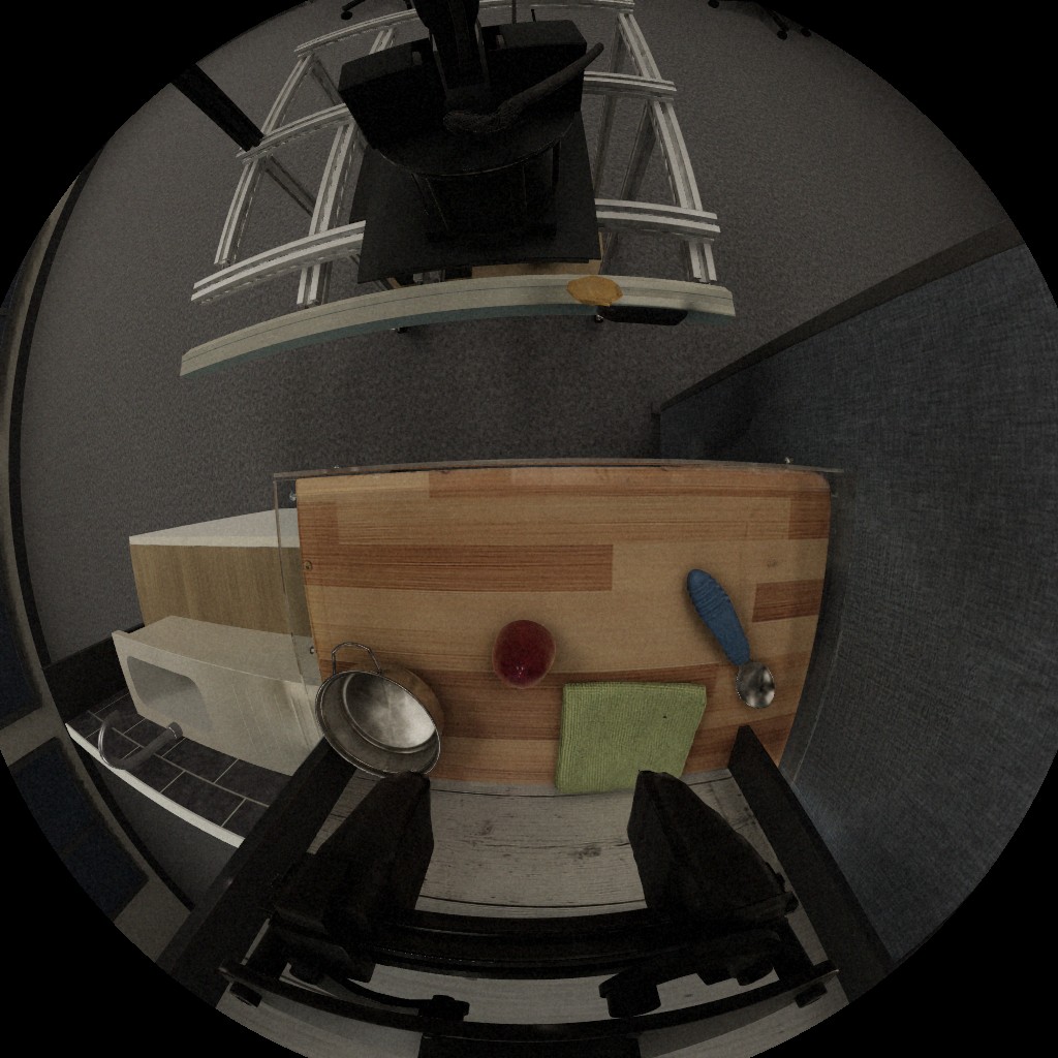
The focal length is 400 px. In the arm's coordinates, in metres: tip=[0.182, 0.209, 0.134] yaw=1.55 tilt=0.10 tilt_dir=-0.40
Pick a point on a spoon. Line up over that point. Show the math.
Spoon: pixel (757, 696)
Where the gripper would land: (540, 599)
Gap right in the image ≈ 0.173 m
Gap up in the image ≈ -0.083 m
Image right, in the arm's axes = (cos(yaw), sin(yaw)) = (cos(1.55), sin(1.55)) = (0.021, 1.000)
Image up, in the arm's axes = (-sin(yaw), cos(yaw)) = (-1.000, 0.021)
Move = gap right × image right + gap up × image up = 0.173 × (0.021, 1.000) + (-0.083) × (-1.000, 0.021) = (0.087, 0.171) m
Target = tip + move = (0.182, 0.209) + (0.087, 0.171) = (0.269, 0.380) m
Length of the move = √(0.087² + 0.171²) = 0.192 m
Lined up already (within 0.02 m)? 0.192 ≥ 0.02, so no
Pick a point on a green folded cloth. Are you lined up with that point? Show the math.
Green folded cloth: pixel (645, 736)
Where the gripper would land: (540, 599)
Gap right in the image ≈ 0.080 m
Gap up in the image ≈ -0.107 m
Image right, in the arm's axes = (cos(yaw), sin(yaw)) = (cos(1.55), sin(1.55)) = (0.021, 1.000)
Image up, in the arm's axes = (-sin(yaw), cos(yaw)) = (-1.000, 0.021)
Move = gap right × image right + gap up × image up = 0.080 × (0.021, 1.000) + (-0.107) × (-1.000, 0.021) = (0.109, 0.078) m
Target = tip + move = (0.182, 0.209) + (0.109, 0.078) = (0.291, 0.287) m
Length of the move = √(0.109² + 0.078²) = 0.134 m
Lined up (within 0.02 m)? 0.134 ≥ 0.02, so no
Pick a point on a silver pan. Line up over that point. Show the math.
Silver pan: pixel (363, 713)
Where the gripper would land: (540, 599)
Gap right in the image ≈ -0.140 m
Gap up in the image ≈ -0.103 m
Image right, in the arm's axes = (cos(yaw), sin(yaw)) = (cos(1.55), sin(1.55)) = (0.021, 1.000)
Image up, in the arm's axes = (-sin(yaw), cos(yaw)) = (-1.000, 0.021)
Move = gap right × image right + gap up × image up = -0.140 × (0.021, 1.000) + (-0.103) × (-1.000, 0.021) = (0.100, -0.142) m
Target = tip + move = (0.182, 0.209) + (0.100, -0.142) = (0.282, 0.067) m
Length of the move = √(0.100² + (-0.142)²) = 0.174 m
Lined up already (within 0.02 m)? 0.174 ≥ 0.02, so no
